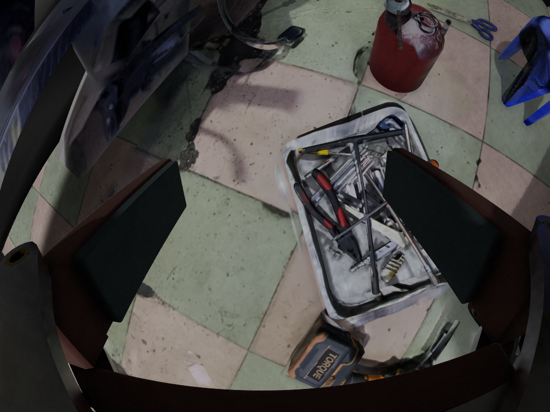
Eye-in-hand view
Give the depth of the red handled pliers located at x=333, y=232 relative to the camera. Answer in cm.
=> 44.3
how much further back is the surface at x=446, y=338 compared to the surface at x=93, y=372
Answer in cm.
=> 30.4
Camera-to-surface at x=158, y=196 range? Answer in cm.
=> 7.5
Where along the depth axis is the surface at x=415, y=380, counting from the camera? Answer in cm.
=> 1.8
